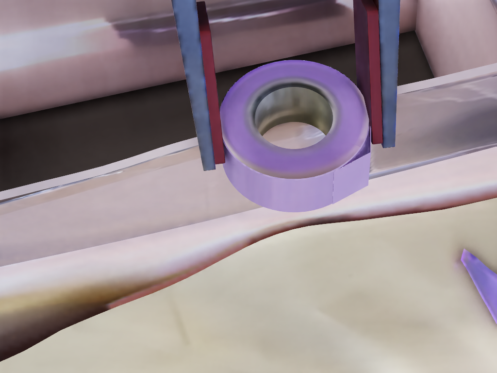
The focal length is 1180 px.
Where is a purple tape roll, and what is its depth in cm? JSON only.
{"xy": [282, 97], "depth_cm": 35.3}
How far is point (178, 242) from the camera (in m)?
0.484
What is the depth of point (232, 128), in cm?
34.1
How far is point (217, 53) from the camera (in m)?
0.647
